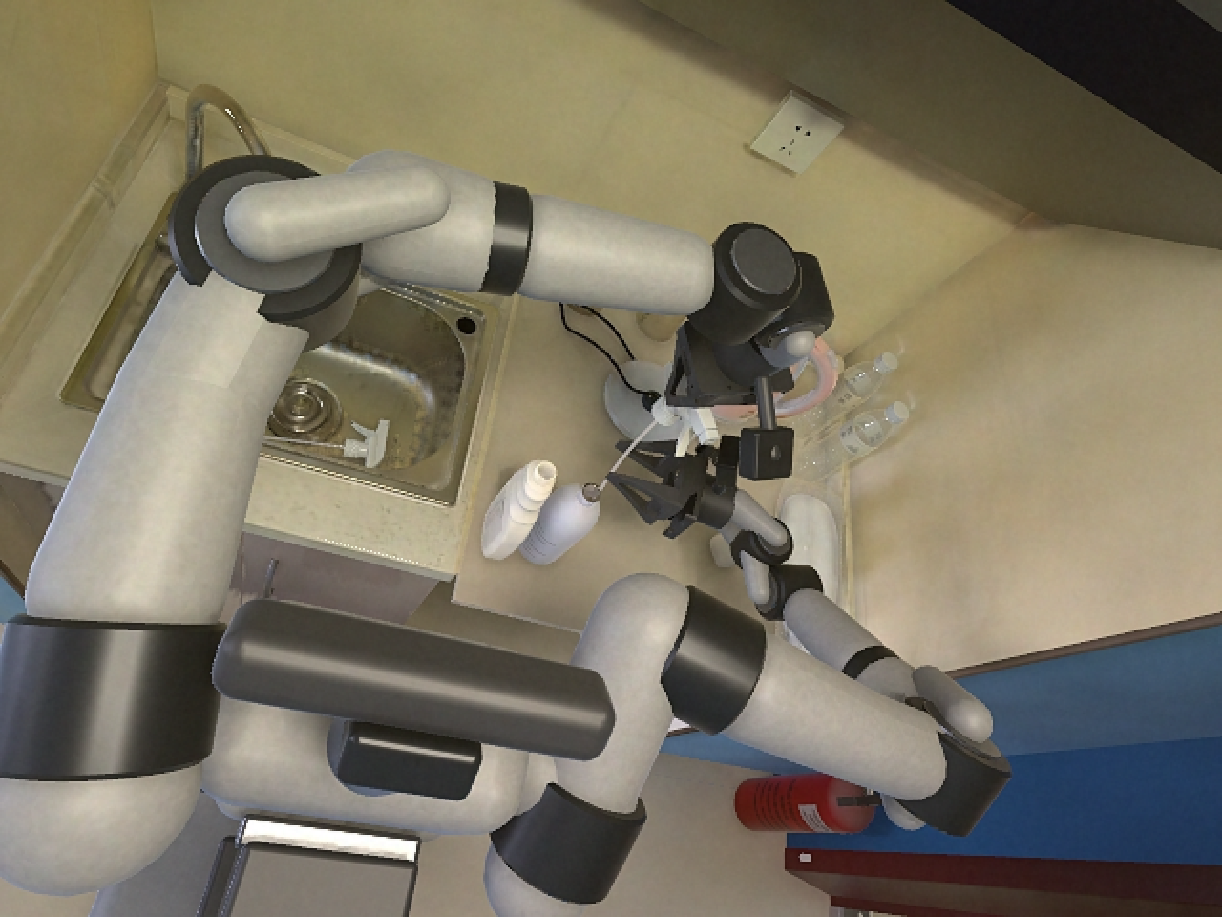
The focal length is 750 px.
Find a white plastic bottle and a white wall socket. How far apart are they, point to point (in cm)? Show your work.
White plastic bottle: pixel (506, 526), depth ~ 92.3 cm
White wall socket: pixel (802, 117), depth ~ 98.0 cm
Gap across the image ~ 65.3 cm
Depth gap = 98.0 - 92.3 = 5.7 cm
Total distance = sqrt(gap across the image**2 + depth gap**2) = sqrt(65.3**2 + 5.7**2) = 65.5 cm
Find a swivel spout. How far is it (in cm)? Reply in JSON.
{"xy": [241, 117], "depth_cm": 76.4}
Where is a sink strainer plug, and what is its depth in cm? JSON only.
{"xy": [293, 405], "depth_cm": 118.6}
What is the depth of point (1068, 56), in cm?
52.4
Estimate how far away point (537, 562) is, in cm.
103.4
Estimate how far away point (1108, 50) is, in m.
0.518
